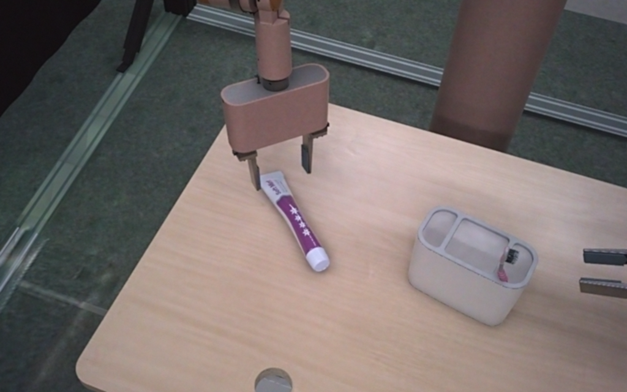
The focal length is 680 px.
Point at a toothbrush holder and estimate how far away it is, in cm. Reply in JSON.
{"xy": [450, 264], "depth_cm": 87.7}
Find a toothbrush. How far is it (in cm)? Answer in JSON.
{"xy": [501, 275], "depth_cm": 84.3}
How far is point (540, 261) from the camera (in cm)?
100.8
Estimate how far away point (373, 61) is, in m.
2.135
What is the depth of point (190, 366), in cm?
88.3
